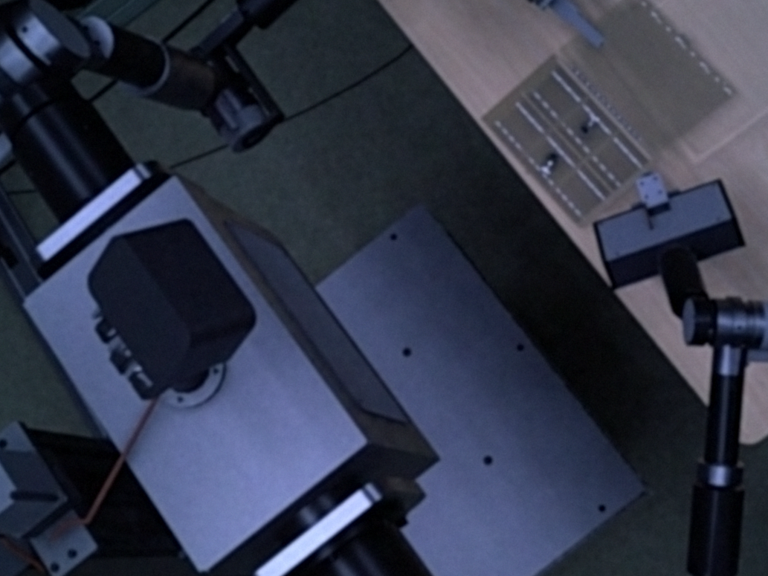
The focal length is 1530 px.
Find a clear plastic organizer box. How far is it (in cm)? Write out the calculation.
Location: (614, 79)
Endpoints: (530, 175), (686, 37)
Size in pixels = sqrt((686 - 530)^2 + (175 - 37)^2) = 208 px
True size ≈ 25.1 cm
Depth = focal length * true size / size in pixels = 1530 * 25.1 / 208 = 184.6 cm
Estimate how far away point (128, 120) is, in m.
2.721
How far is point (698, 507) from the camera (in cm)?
157.4
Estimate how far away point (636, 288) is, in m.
1.833
